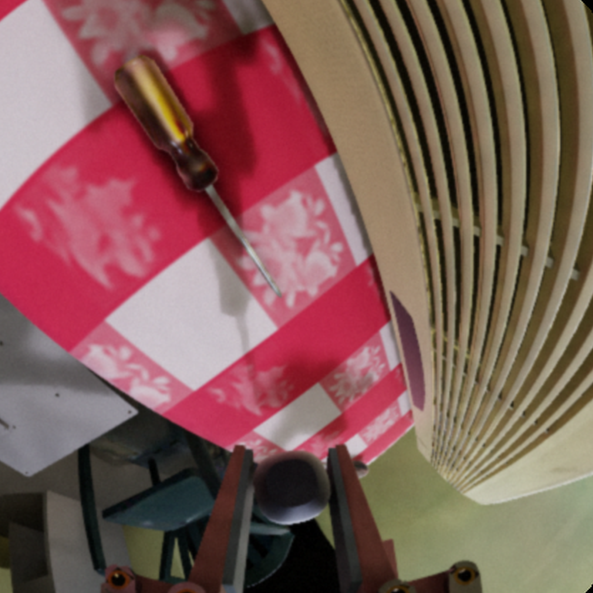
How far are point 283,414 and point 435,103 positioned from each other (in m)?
0.301

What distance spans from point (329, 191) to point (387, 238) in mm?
78

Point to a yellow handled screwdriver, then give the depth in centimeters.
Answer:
(130, 78), 8.9 centimeters

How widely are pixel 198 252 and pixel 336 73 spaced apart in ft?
0.425

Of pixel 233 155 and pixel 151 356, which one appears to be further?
pixel 151 356

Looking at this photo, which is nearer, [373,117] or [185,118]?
[373,117]

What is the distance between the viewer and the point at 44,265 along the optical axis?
12.3cm

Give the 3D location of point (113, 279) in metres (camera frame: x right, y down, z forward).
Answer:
(-0.111, -0.011, 0.150)

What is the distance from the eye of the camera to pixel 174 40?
0.102 m

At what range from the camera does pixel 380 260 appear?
163mm

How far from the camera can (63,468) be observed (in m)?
0.992

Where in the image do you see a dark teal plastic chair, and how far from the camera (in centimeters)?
(168, 509), 79.8 centimeters

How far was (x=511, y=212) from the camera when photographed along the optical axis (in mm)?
63

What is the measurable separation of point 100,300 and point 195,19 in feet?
0.586

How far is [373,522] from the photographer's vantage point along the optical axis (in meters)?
0.066

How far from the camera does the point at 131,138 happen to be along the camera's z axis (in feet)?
0.396

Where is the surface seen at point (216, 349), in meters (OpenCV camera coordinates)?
(-0.061, 0.040, 0.213)

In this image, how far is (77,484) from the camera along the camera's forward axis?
1081 millimetres

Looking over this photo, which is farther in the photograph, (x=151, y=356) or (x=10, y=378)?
(x=10, y=378)
